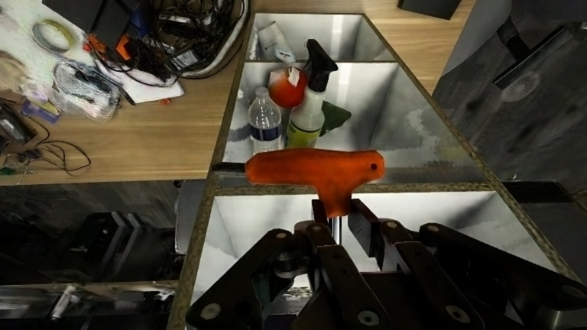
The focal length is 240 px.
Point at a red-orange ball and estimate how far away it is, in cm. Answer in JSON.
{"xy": [287, 88], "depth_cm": 41.1}
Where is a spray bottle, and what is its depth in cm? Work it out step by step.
Position in the image: (304, 131)
Edge pixels: (290, 115), (323, 123)
Size in the image = sqrt((323 - 290)**2 + (123 - 115)**2) = 34 px
True size ~ 6.5 cm
Depth = focal length * true size / size in the image = 240 * 6.5 / 34 = 45.9 cm
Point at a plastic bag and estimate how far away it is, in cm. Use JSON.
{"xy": [90, 86], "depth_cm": 76.8}
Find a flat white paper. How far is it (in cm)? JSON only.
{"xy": [140, 88], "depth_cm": 79.6}
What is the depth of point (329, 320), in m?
0.073
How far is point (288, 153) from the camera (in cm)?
15.5
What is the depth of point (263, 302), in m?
0.099
